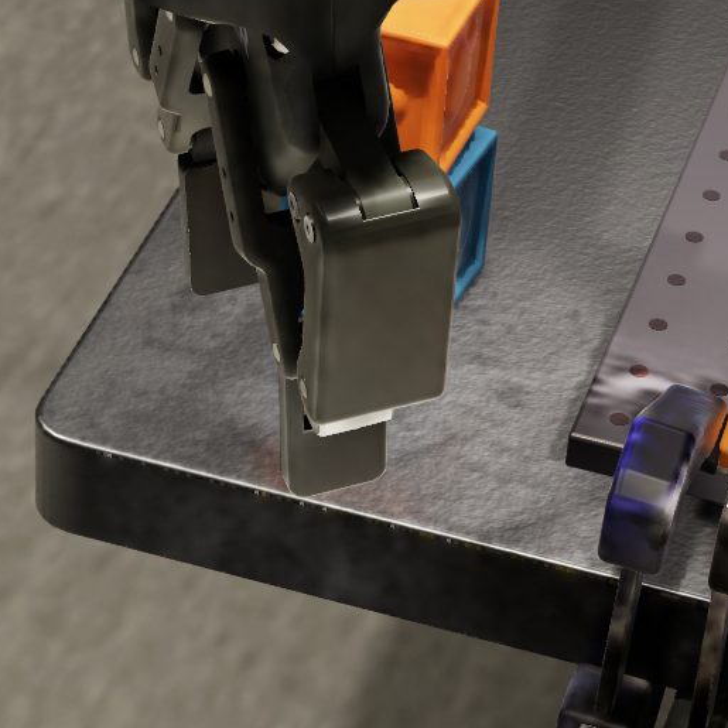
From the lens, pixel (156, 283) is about 103.7 cm away.
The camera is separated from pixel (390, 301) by 60.1 cm.
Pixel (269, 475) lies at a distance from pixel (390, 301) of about 36.8 cm.
